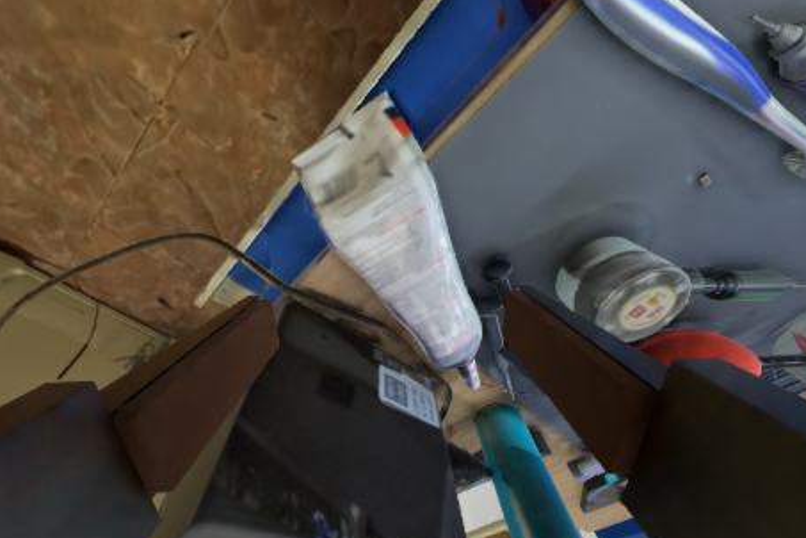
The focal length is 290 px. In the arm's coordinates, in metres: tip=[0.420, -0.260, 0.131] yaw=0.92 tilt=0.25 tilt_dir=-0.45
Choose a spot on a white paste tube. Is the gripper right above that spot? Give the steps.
White paste tube: at (427, 293)
Where the gripper would land: (381, 225)
Offset right in the picture ≈ 0.022 m
Offset up in the picture ≈ -0.034 m
Picture right, in the arm's axes = (cos(yaw), sin(yaw)) = (cos(0.92), sin(0.92)) = (0.606, 0.796)
Picture up, in the arm's axes = (-sin(yaw), cos(yaw)) = (-0.796, 0.606)
Move = offset right * picture right + offset up * picture up = 0.022 * (0.606, 0.796) + (-0.034) * (-0.796, 0.606) = (0.040, -0.003) m
Goal = tip + move = (0.420, -0.260) + (0.040, -0.003) = (0.460, -0.263) m
Length of the move = sqrt(0.040^2 + (-0.003)^2) = 0.040 m
Lined up (within 0.02 m)? 0.040 >= 0.02, so no
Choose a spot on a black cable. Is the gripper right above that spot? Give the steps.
Black cable: at (253, 264)
Where the gripper would land: (381, 225)
Offset right in the picture ≈ -0.080 m
Offset up in the picture ≈ -0.028 m
Picture right, in the arm's axes = (cos(yaw), sin(yaw)) = (cos(0.92), sin(0.92)) = (0.606, 0.796)
Picture up, in the arm's axes = (-sin(yaw), cos(yaw)) = (-0.796, 0.606)
Move = offset right * picture right + offset up * picture up = -0.080 * (0.606, 0.796) + (-0.028) * (-0.796, 0.606) = (-0.026, -0.081) m
Goal = tip + move = (0.420, -0.260) + (-0.026, -0.081) = (0.394, -0.341) m
Length of the move = sqrt((-0.026)^2 + (-0.081)^2) = 0.085 m
Lined up (within 0.02 m)? 0.085 >= 0.02, so no
